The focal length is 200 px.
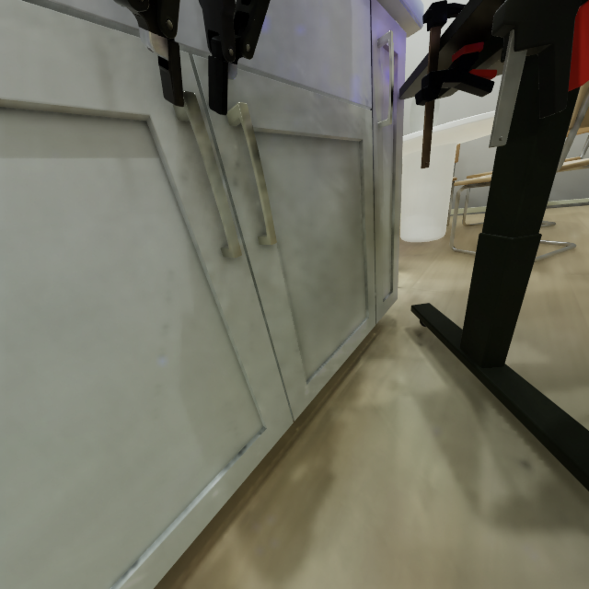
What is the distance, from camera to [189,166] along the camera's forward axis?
222mm

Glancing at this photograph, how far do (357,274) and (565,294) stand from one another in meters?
0.95

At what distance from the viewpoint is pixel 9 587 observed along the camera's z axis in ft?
0.60

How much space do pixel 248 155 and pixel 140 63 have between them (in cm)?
11.8

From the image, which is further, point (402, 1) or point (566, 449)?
point (402, 1)

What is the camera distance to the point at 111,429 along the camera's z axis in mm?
219

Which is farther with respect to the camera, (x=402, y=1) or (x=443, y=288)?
(x=443, y=288)

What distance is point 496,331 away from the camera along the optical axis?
0.44 meters

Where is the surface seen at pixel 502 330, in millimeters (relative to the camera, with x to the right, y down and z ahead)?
(453, 79, 442)

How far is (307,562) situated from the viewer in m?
0.33

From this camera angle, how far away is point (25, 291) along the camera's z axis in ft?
0.53

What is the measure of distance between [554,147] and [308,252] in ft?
1.34

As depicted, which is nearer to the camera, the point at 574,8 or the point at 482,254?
the point at 574,8

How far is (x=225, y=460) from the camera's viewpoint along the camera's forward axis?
338mm

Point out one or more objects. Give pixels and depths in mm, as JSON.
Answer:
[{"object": "narrow cabinet door", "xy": [385, 118], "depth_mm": 530}]

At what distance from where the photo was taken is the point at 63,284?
177 mm

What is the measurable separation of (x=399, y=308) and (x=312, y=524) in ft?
2.65

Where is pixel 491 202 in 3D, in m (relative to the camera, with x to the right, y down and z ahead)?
(0.387, -0.180, 0.399)
